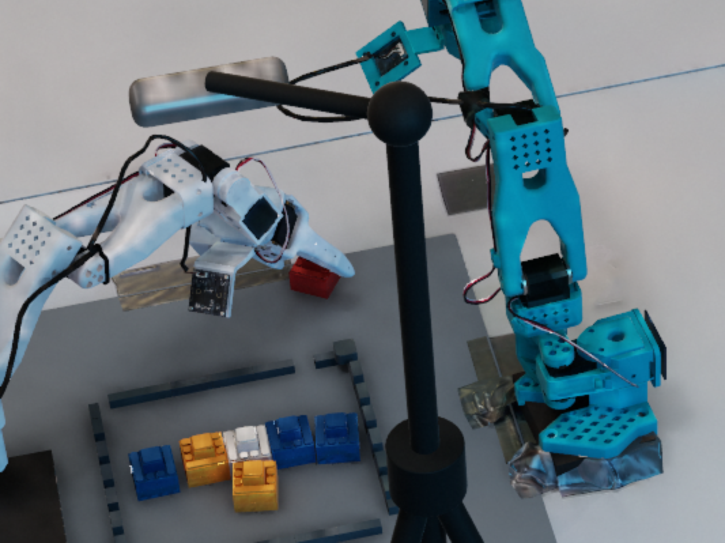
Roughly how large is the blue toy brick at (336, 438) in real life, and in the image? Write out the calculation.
Real size ≈ 3.8 cm
Edges: (335, 412), (338, 462)
Size in the image = √((338 - 335)² + (462 - 412)²) = 50 px
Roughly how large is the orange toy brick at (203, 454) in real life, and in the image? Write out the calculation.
Real size ≈ 3.7 cm
Edges: (199, 434), (209, 483)
Size in the image = √((209 - 199)² + (483 - 434)²) = 50 px
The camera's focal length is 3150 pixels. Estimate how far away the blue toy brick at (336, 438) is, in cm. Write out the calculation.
Depth = focal length × real size / size in the image = 3150 × 3.8 / 50 = 239.4 cm
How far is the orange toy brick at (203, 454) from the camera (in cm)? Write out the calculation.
Depth = focal length × real size / size in the image = 3150 × 3.7 / 50 = 233.1 cm
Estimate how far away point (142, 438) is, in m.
2.372
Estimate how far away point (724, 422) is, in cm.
235.9
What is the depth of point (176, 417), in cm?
238.6
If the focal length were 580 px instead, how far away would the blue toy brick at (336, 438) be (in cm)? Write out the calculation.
Depth = focal length × real size / size in the image = 580 × 3.8 / 50 = 44.1 cm
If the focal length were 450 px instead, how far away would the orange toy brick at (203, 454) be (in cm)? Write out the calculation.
Depth = focal length × real size / size in the image = 450 × 3.7 / 50 = 33.3 cm
